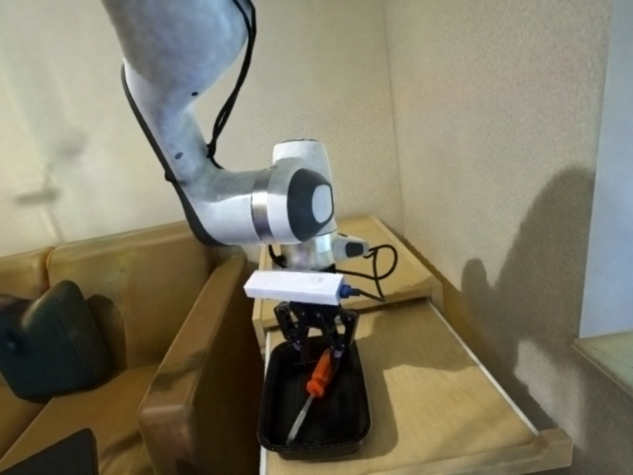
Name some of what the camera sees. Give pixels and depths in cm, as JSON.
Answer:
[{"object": "orange screwdriver", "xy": [324, 369], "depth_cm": 56.3}, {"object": "dark soft furnishing", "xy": [44, 345], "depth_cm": 92.6}]

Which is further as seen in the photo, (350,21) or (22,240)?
(22,240)

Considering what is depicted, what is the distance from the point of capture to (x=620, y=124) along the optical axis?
391 mm

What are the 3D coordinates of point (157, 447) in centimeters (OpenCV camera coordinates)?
(-28.4, 37.0, 58.8)

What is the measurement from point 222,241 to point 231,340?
1.581ft

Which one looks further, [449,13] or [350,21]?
[350,21]

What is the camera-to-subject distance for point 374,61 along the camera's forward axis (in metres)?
1.087

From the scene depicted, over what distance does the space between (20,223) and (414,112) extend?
1.383 m

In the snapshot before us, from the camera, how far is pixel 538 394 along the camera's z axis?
1.974 ft

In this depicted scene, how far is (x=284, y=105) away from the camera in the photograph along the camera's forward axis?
1.108 meters

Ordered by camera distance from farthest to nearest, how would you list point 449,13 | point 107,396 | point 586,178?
point 107,396, point 449,13, point 586,178

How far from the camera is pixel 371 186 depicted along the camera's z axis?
121.3 cm

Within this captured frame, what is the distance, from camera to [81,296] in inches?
39.33

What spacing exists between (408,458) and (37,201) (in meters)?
1.375

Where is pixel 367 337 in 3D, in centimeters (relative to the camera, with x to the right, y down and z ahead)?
(9.2, 19.0, 67.0)

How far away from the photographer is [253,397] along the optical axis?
0.933 meters

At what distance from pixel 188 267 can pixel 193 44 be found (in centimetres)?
94.7

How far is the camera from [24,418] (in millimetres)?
969
